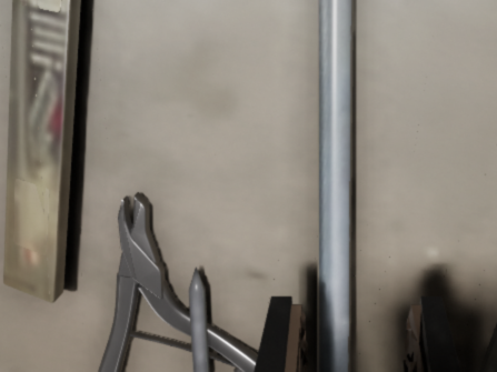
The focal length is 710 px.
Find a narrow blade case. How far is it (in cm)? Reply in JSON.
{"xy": [46, 119], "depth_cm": 15.5}
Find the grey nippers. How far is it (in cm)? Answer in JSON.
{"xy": [139, 267], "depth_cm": 16.9}
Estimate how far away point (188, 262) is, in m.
0.174
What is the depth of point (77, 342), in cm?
17.9
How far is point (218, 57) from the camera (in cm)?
16.3
